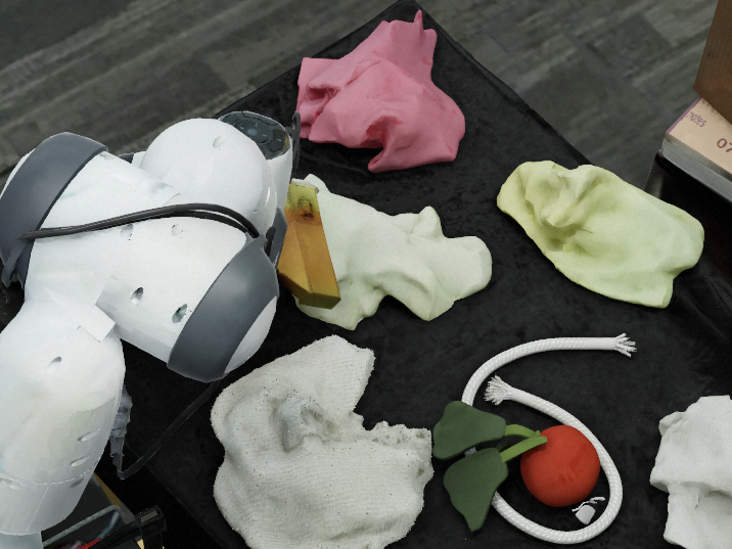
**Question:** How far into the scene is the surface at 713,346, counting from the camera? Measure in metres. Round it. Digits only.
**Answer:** 2.3

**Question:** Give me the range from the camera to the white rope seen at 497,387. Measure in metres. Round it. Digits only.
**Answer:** 2.3

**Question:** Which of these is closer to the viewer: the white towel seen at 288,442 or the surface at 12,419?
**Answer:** surface at 12,419

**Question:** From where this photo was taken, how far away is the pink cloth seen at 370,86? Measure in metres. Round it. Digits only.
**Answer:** 2.4

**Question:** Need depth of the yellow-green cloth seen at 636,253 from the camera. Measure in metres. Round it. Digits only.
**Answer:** 2.4

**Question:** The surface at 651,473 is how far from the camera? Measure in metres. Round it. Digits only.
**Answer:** 2.2

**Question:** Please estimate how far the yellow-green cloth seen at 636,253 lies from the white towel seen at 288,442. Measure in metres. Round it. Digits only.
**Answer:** 0.4

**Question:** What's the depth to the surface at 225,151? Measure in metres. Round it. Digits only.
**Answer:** 1.7

